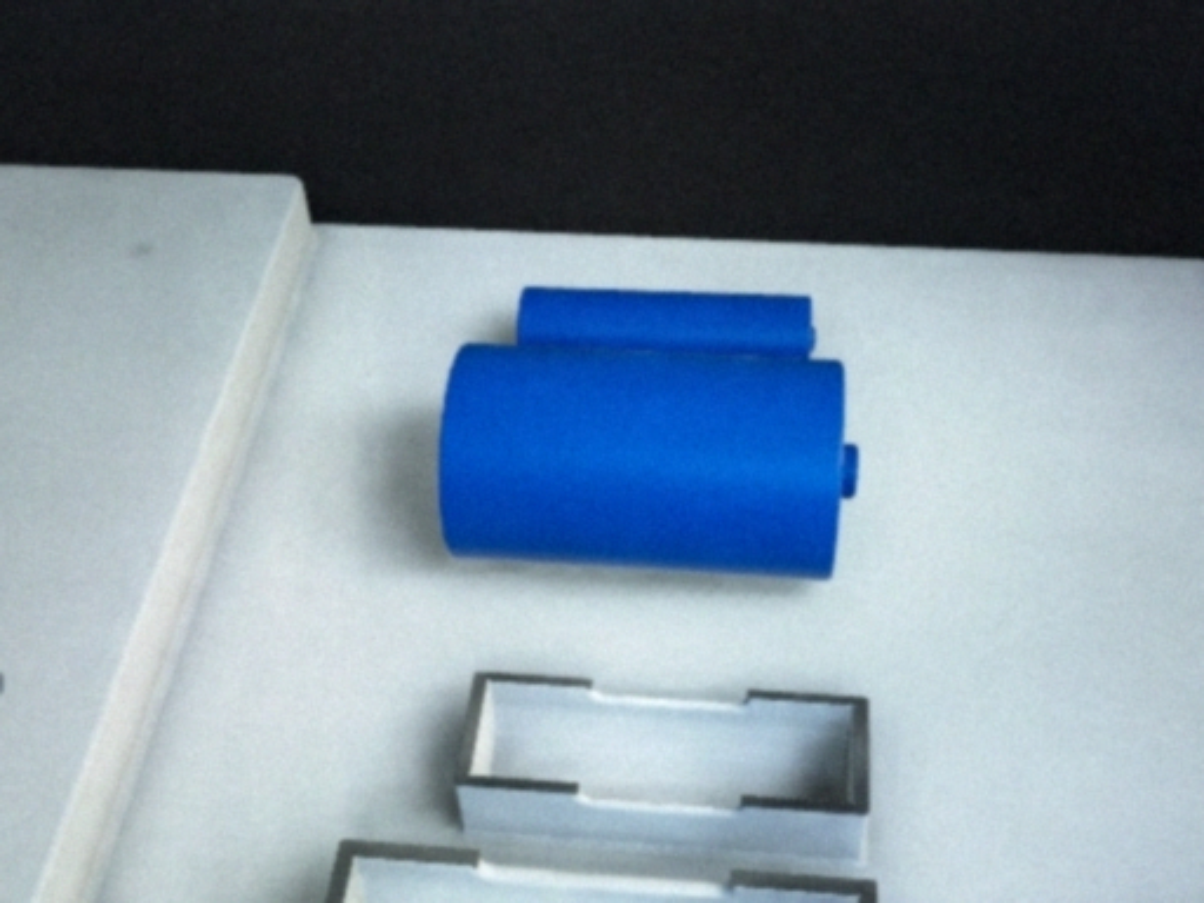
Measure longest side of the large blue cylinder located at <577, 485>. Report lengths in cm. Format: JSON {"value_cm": 6.2}
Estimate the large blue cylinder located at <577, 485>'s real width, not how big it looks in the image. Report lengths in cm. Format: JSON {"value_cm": 3.2}
